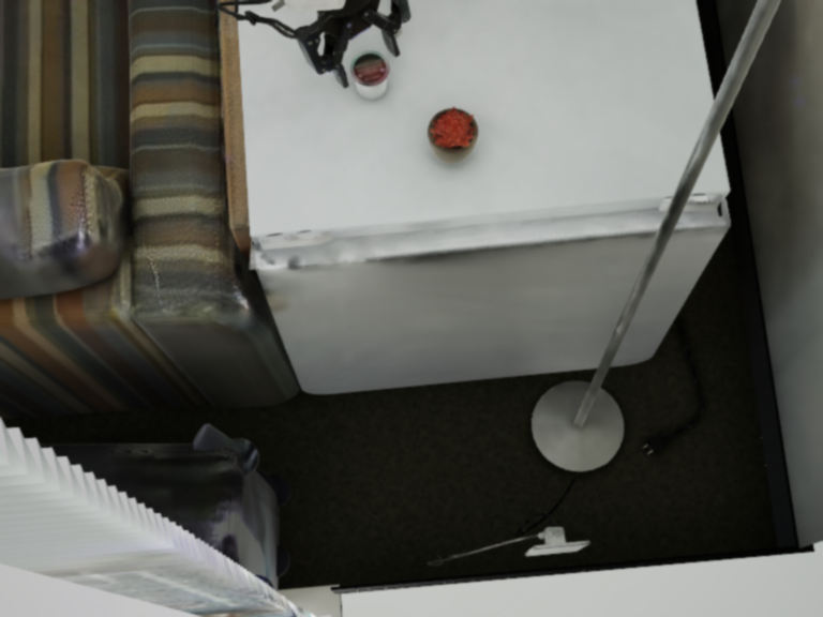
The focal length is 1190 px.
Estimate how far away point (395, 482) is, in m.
2.054
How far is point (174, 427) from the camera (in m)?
2.088
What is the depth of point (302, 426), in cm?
208.5
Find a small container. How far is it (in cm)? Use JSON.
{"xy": [457, 141], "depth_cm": 143.2}
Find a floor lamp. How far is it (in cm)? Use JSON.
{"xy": [583, 434], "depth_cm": 204.9}
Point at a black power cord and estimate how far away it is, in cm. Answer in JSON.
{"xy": [656, 445], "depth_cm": 205.1}
